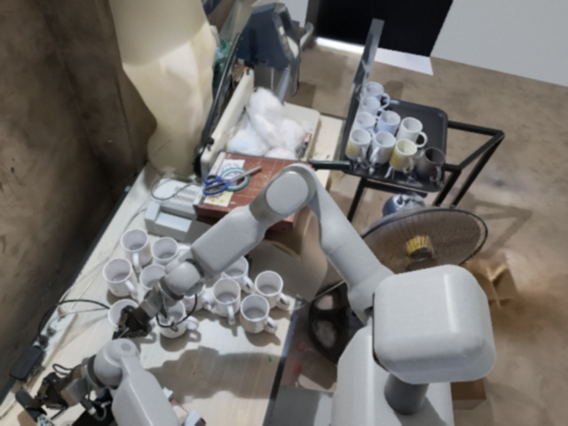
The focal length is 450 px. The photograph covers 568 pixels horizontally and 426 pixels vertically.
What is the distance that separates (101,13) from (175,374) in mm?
995

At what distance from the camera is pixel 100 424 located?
107.4 centimetres

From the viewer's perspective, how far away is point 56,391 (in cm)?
104.5

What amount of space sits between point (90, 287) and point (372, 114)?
4.135ft

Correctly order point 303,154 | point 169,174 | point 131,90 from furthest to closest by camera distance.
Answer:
point 303,154 > point 169,174 > point 131,90

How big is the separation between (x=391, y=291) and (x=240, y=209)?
1.502ft

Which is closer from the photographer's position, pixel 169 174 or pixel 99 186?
pixel 169 174

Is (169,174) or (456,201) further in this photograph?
(456,201)

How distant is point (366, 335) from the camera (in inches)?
35.79

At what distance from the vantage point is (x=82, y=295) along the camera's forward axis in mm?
1373

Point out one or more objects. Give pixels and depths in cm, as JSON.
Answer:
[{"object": "white mug", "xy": [253, 309], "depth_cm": 139.4}, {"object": "paper cutter", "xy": [222, 120], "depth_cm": 161.7}]

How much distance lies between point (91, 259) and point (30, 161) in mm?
355

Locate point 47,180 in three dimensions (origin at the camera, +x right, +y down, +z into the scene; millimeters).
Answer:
(-734, -100, 1390)

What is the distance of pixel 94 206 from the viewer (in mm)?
1720

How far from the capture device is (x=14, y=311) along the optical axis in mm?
1381

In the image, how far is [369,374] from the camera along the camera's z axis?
859 mm

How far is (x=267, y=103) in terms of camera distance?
5.697 feet

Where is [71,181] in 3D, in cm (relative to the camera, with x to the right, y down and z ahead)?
(-72.2, -10.7, 152.2)
